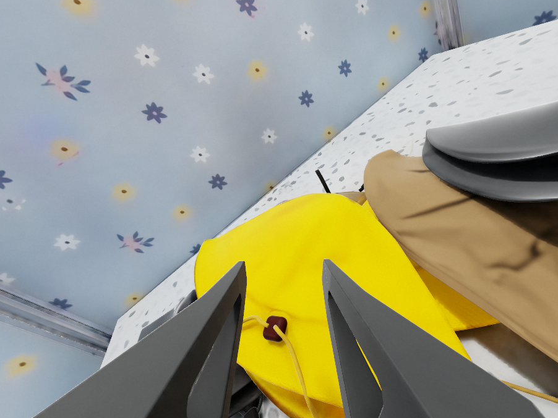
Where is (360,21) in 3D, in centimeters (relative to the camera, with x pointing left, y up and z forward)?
(-20.6, 46.4, 51.0)

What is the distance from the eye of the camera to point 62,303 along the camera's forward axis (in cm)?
50.0

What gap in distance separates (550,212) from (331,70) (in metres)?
0.522

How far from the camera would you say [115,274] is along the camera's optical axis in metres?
0.514

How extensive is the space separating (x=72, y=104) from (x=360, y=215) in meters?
0.521

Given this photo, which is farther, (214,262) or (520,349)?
(214,262)

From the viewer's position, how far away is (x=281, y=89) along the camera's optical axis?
50.2 centimetres

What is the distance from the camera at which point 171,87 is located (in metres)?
0.441

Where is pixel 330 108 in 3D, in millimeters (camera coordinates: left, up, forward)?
(-140, 264, 553)

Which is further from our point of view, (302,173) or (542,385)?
(302,173)

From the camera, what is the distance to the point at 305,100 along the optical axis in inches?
20.74

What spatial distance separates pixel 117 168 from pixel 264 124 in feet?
1.038

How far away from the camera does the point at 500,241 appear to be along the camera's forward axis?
148mm

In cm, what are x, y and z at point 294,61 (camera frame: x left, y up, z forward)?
(-4.0, 34.5, 49.3)

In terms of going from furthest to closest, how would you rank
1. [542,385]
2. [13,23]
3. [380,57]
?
[380,57] > [13,23] > [542,385]

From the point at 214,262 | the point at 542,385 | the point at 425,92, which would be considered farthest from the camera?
the point at 425,92

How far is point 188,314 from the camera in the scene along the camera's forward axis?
6.4 centimetres

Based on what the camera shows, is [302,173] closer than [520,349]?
No

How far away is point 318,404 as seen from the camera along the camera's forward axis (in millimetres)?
163

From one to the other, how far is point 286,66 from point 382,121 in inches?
10.15

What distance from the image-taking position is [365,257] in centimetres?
17.5

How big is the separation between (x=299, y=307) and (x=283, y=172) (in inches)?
16.65

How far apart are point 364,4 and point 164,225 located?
706 millimetres
